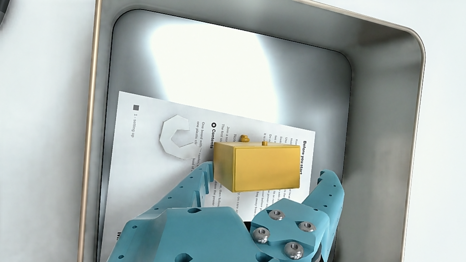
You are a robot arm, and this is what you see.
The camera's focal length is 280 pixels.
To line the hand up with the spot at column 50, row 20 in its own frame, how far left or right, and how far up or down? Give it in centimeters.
To line the gripper up with the spot at column 50, row 20 in its own frame, it should move 10.3 centimeters to the left and 8.0 centimeters up.

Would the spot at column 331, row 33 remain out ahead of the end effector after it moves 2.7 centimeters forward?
yep

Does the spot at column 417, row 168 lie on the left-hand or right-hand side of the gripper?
To bring the tool in line with the spot at column 417, row 168, nudge it right.

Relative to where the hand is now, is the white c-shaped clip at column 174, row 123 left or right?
In the photo, the white c-shaped clip at column 174, row 123 is found to the left of the gripper.

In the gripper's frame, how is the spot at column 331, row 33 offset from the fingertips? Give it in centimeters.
The TCP reaches the spot at column 331, row 33 after a tool-frame translation of 5.8 centimeters to the right, 7.2 centimeters up and 3.9 centimeters forward.

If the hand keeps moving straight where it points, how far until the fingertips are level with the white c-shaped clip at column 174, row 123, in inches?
Looking down the gripper's axis, the fingertips are behind the white c-shaped clip at column 174, row 123 by 0.4 inches.

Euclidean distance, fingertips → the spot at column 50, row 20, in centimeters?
Measured at the fingertips, my distance to the spot at column 50, row 20 is 13.2 centimeters.

